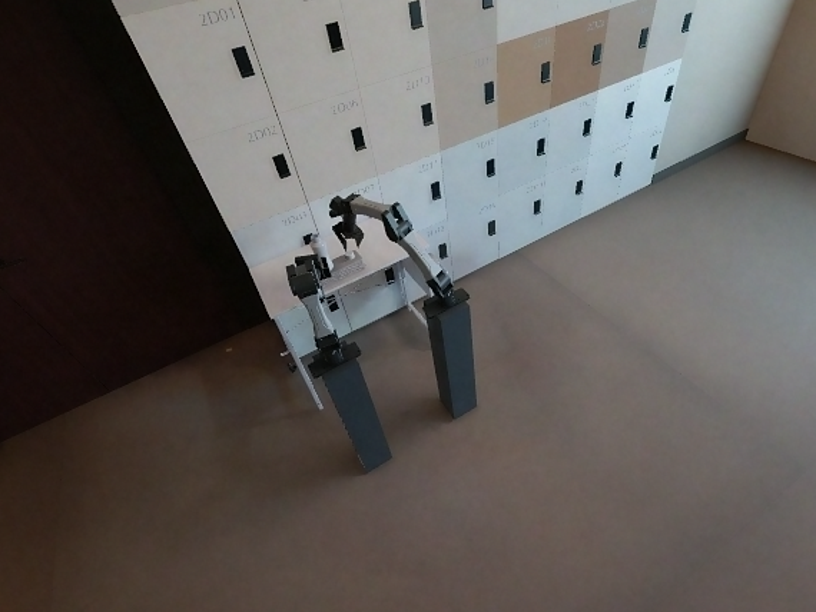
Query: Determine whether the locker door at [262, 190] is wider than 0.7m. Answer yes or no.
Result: no
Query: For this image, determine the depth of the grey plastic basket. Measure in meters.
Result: 2.00
